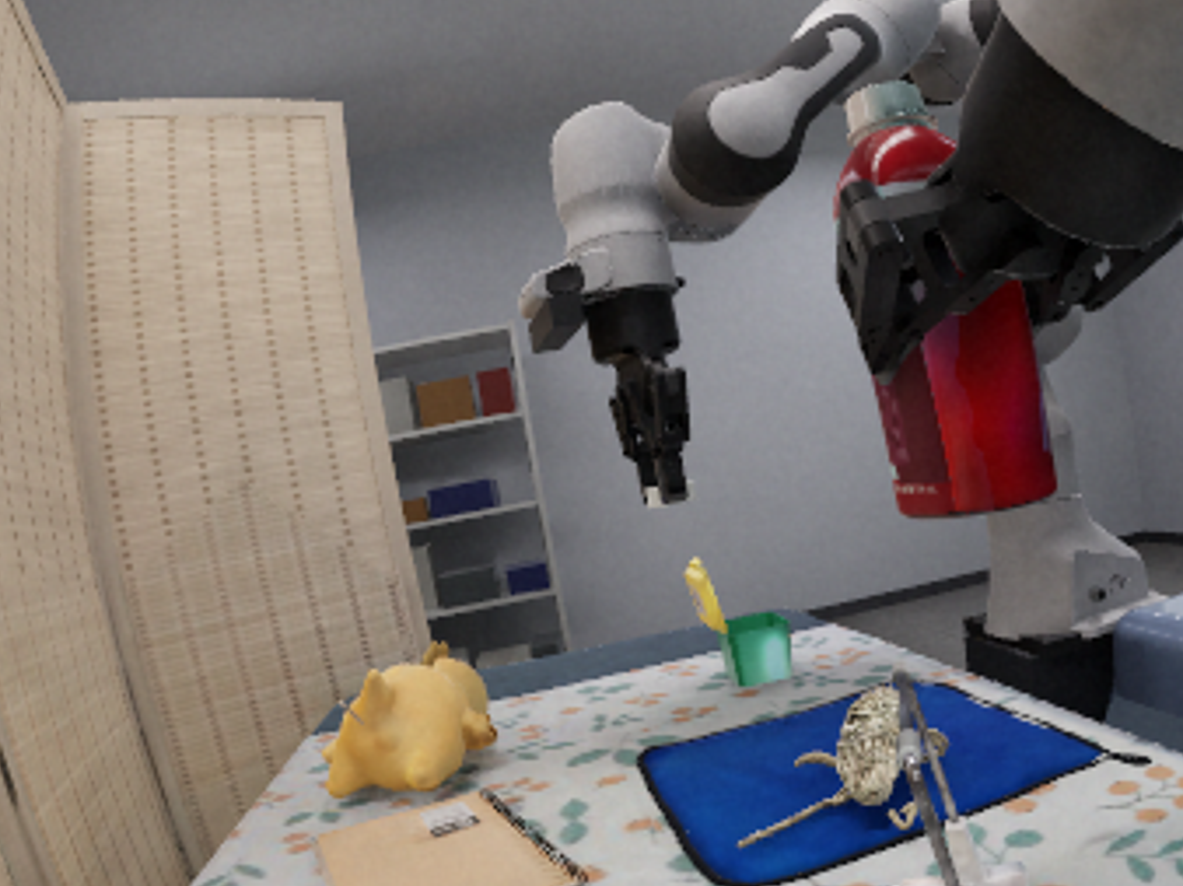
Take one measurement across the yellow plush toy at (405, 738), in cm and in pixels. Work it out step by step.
True size ≈ 11.4 cm
Endpoints: (375, 669), (429, 791)
Size in the image = √((429 − 375)² + (791 − 669)²) = 133 px
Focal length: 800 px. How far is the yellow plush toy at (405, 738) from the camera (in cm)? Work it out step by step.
Distance from the camera = focal length × true size / size in the image = 800 × 11.4 / 133 = 68.6 cm
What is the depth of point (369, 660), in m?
1.15
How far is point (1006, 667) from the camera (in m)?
0.80
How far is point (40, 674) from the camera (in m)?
0.61
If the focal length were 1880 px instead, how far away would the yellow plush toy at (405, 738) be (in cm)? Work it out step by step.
Distance from the camera = focal length × true size / size in the image = 1880 × 11.4 / 133 = 161.1 cm
